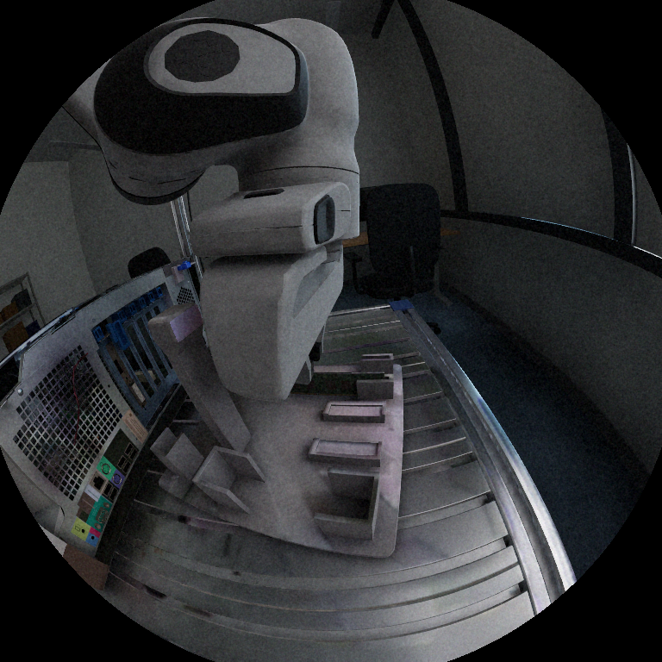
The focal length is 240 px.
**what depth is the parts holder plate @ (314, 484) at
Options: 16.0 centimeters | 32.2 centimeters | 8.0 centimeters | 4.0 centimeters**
16.0 centimeters

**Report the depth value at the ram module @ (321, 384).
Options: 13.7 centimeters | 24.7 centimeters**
24.7 centimeters

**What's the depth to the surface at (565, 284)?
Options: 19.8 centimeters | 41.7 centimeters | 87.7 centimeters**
87.7 centimeters

